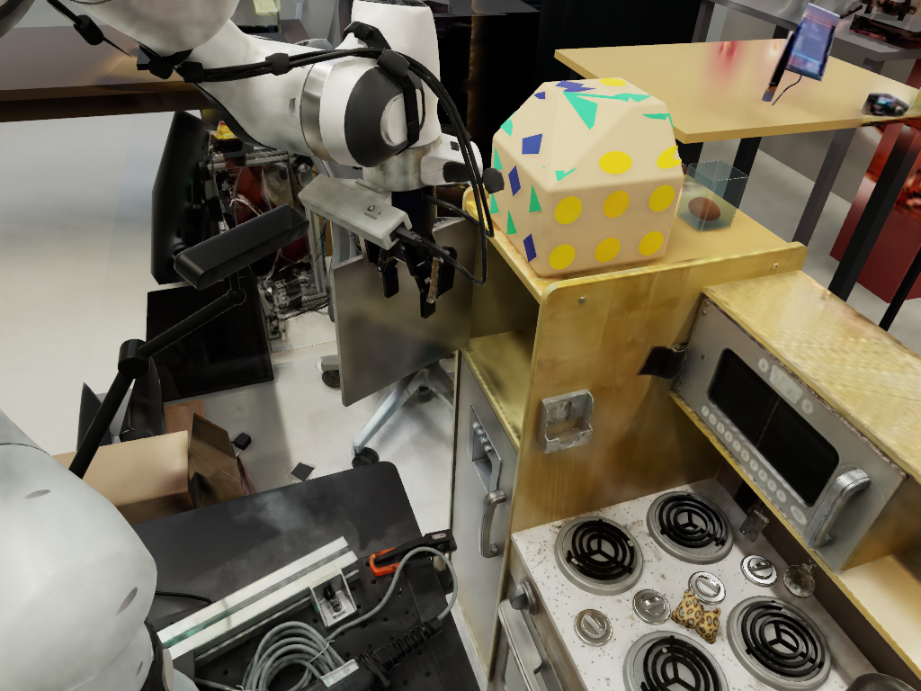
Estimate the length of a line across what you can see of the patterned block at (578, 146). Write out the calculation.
Physical size ≈ 23.5 cm
Edge pixels: (569, 81), (597, 267)
Apparent size = √((597 - 569)² + (267 - 81)²) = 188 px
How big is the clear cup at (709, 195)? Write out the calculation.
Physical size ≈ 10.9 cm
Edge pixels: (697, 231), (722, 160)
Apparent size = √((722 - 697)² + (231 - 160)²) = 75 px
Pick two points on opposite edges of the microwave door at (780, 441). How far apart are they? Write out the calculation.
Physical size ≈ 30.4 cm
Edge pixels: (686, 358), (875, 525)
Apparent size = √((875 - 686)² + (525 - 358)²) = 252 px
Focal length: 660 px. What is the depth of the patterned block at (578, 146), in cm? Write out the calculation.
Depth = focal length · physical size / apparent size = 660 · 23.5 / 188 = 82.5 cm
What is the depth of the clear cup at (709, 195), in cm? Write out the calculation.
Depth = focal length · physical size / apparent size = 660 · 10.9 / 75 = 95.9 cm
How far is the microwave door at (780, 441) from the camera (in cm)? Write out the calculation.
Depth = focal length · physical size / apparent size = 660 · 30.4 / 252 = 79.6 cm
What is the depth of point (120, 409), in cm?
200.3
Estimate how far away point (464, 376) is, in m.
1.139
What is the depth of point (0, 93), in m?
2.012
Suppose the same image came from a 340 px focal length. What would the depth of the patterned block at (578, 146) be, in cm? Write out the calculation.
Depth = focal length · physical size / apparent size = 340 · 23.5 / 188 = 42.5 cm
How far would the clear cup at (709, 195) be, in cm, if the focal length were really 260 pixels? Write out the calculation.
Depth = focal length · physical size / apparent size = 260 · 10.9 / 75 = 37.8 cm
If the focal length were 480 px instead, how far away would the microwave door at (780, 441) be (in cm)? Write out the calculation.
Depth = focal length · physical size / apparent size = 480 · 30.4 / 252 = 57.9 cm
